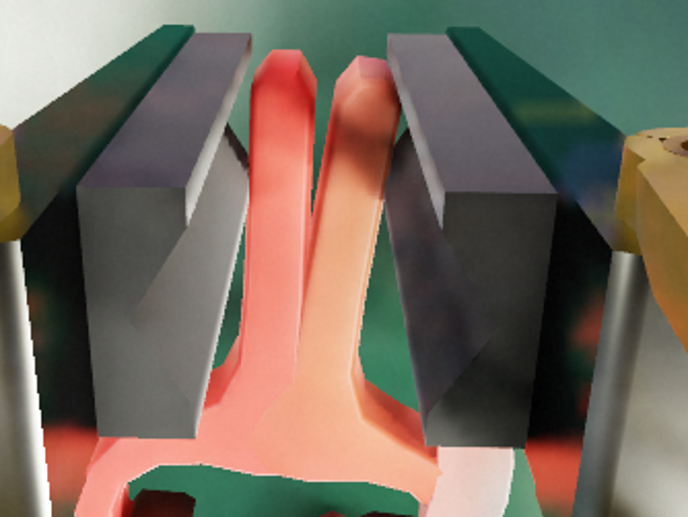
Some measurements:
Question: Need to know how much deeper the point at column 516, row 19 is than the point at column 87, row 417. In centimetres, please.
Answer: The range offset of the point at column 516, row 19 beyond the point at column 87, row 417 is 9.7 cm.

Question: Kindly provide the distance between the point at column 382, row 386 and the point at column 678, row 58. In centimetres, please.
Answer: The real-world distance between the point at column 382, row 386 and the point at column 678, row 58 is approximately 7.8 cm.

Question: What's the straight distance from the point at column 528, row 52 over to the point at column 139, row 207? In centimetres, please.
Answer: Going straight from the point at column 528, row 52 to the point at column 139, row 207 covers 11.5 cm.

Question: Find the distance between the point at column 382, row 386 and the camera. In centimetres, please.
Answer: By my estimate, the point at column 382, row 386 is 19.1 cm from the camera.

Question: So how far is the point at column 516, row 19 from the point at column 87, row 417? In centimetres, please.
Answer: distance from the point at column 516, row 19 to the point at column 87, row 417 is roughly 11.9 cm

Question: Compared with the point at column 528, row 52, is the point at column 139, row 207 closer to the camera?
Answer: yes

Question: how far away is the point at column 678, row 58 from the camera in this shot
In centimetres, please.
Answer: Measured from the camera, the point at column 678, row 58 is 17.0 cm away.

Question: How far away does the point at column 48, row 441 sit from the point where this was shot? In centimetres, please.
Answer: The camera sees the point at column 48, row 441 at a depth of 5.9 cm.

